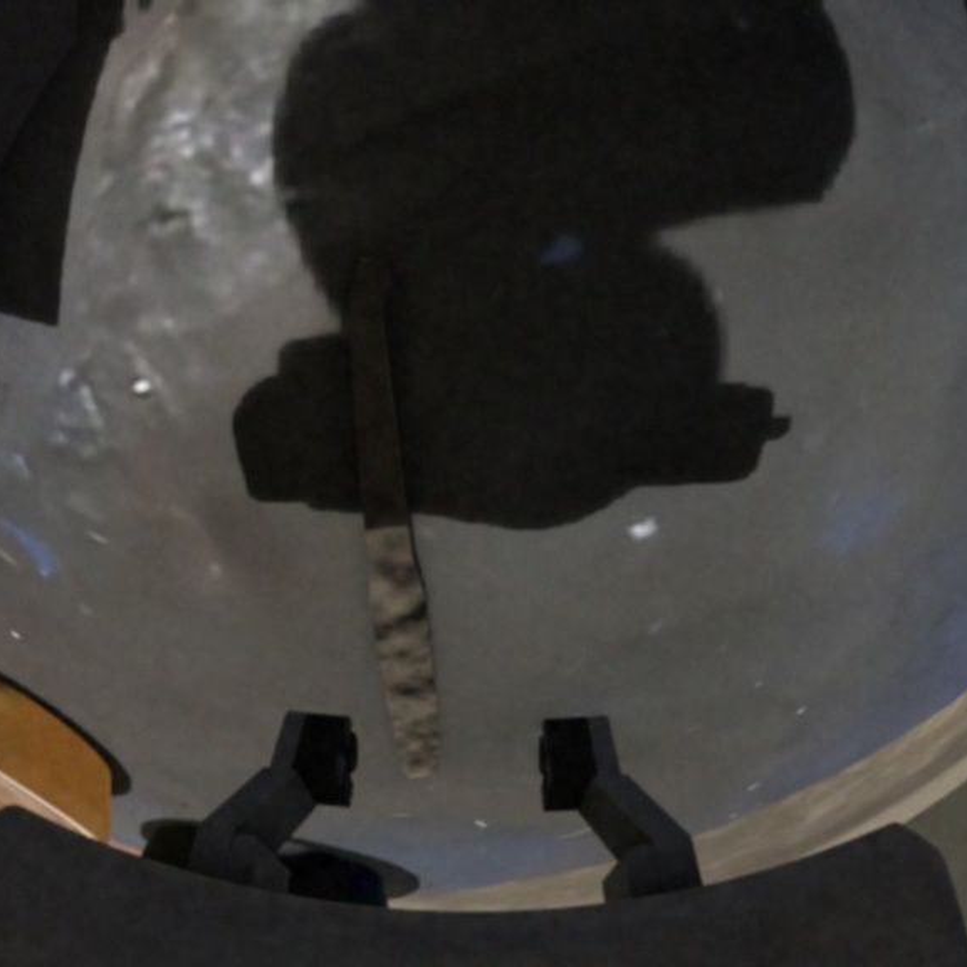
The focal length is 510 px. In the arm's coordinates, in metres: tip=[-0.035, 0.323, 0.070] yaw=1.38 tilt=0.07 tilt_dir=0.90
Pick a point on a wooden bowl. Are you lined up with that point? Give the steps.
Wooden bowl: pixel (27, 747)
Where the gripper would land: (439, 487)
Error right in the image ≈ -0.338 m
Error up in the image ≈ -0.201 m
Image right, in the arm's axes = (cos(yaw), sin(yaw)) = (cos(1.38), sin(1.38)) = (0.190, 0.982)
Image up, in the arm's axes = (-sin(yaw), cos(yaw)) = (-0.982, 0.190)
Move = error right × image right + error up × image up = -0.338 × (0.190, 0.982) + (-0.201) × (-0.982, 0.190) = (0.133, -0.370) m
Goal = tip + move = (-0.035, 0.323) + (0.133, -0.370) = (0.098, -0.047) m
Length of the move = √(0.133² + (-0.370)²) = 0.393 m
Lined up (within 0.02 m)? 0.393 ≥ 0.02, so no
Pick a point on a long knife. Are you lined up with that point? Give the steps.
Long knife: pixel (390, 580)
Where the gripper would land: (439, 487)
Error right in the image ≈ -0.023 m
Error up in the image ≈ -0.042 m
Image right, in the arm's axes = (cos(yaw), sin(yaw)) = (cos(1.38), sin(1.38)) = (0.190, 0.982)
Image up, in the arm's axes = (-sin(yaw), cos(yaw)) = (-0.982, 0.190)
Move = error right × image right + error up × image up = -0.023 × (0.190, 0.982) + (-0.042) × (-0.982, 0.190) = (0.037, -0.031) m
Goal = tip + move = (-0.035, 0.323) + (0.037, -0.031) = (0.002, 0.292) m
Length of the move = √(0.037² + (-0.031)²) = 0.048 m
Lined up (within 0.02 m)? 0.048 ≥ 0.02, so no
